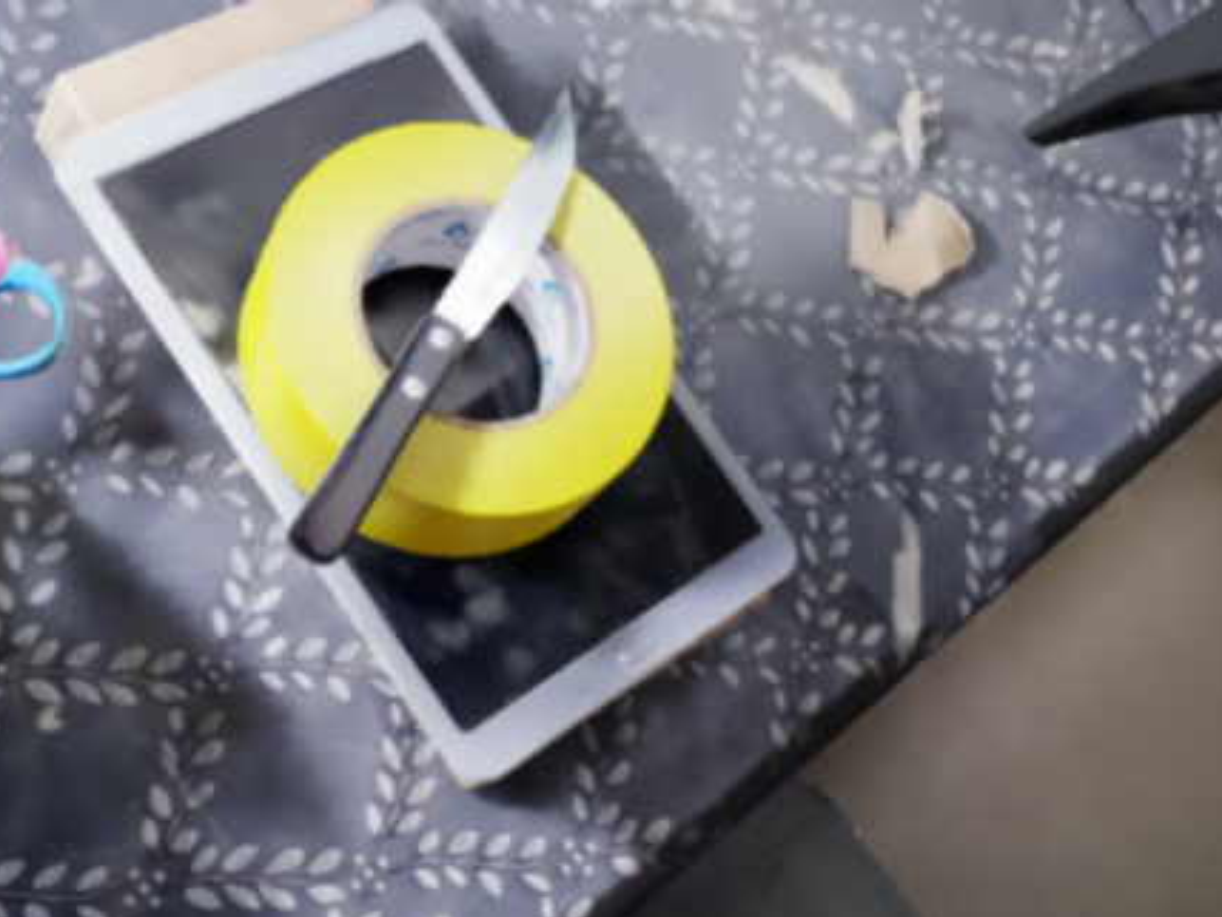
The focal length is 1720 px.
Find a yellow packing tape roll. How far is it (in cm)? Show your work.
Pixel: (622, 380)
Opposite edges: (457, 554), (646, 246)
Apparent size = √((646 − 457)² + (554 − 246)²) = 361 px
True size ≈ 12.2 cm
Depth = focal length × true size ÷ apparent size = 1720 × 12.2 ÷ 361 = 58.1 cm
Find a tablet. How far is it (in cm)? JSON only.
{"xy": [696, 522], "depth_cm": 60.1}
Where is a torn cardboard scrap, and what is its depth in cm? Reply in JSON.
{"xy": [915, 240], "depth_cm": 73.1}
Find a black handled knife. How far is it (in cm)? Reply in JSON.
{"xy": [340, 496], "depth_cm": 49.6}
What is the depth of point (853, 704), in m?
0.656
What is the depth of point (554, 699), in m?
0.563
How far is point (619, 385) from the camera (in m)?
0.558
